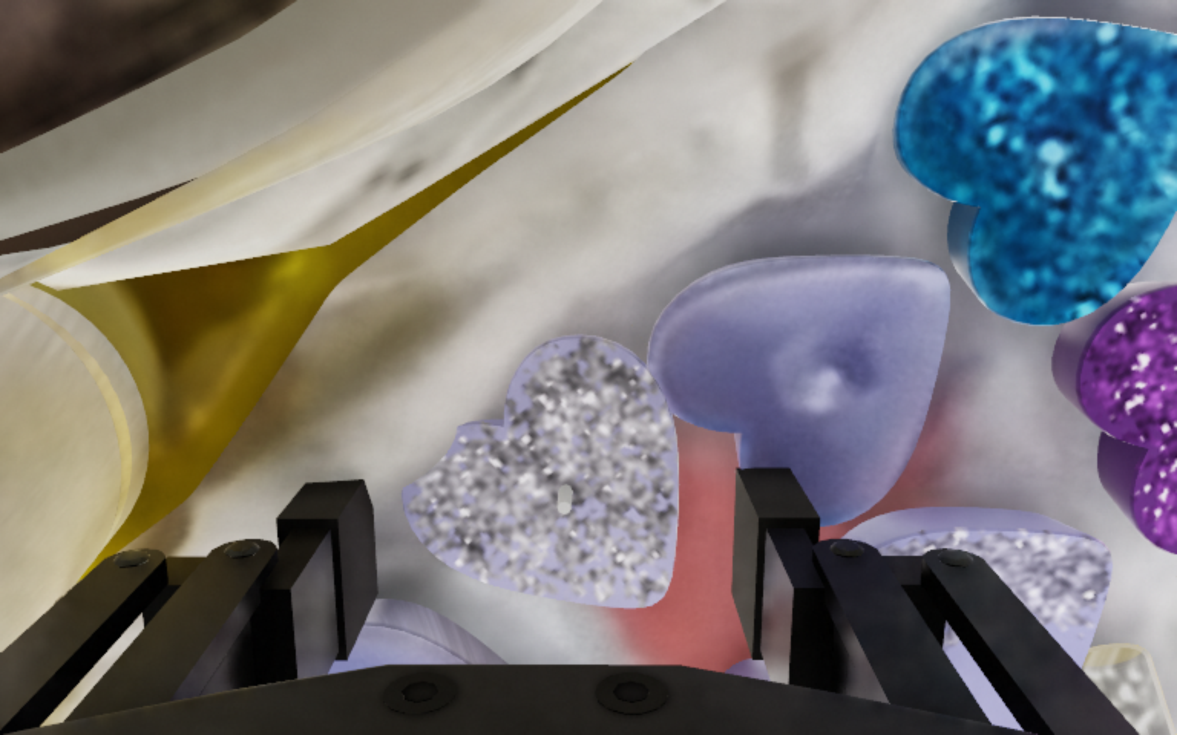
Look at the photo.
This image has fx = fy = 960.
Compute the norm of the vector from the silver glitter heart candle at (601, 418) to the blue glitter heart candle at (1055, 132). In m, please. Round it. 0.06
Teleop here, how wide is the silver glitter heart candle at (601, 418) so I can set the jaws, in m? Round it. 0.03
Estimate the plain lilac heart at (754, 342)'s real width, not how big it looks in the image. In m, please. Round it. 0.03
Guess how far the blue glitter heart candle at (1055, 132) is from the lens. In m, please. Round it. 0.11
Range to the silver glitter heart candle at (601, 418), in m? Round it. 0.12
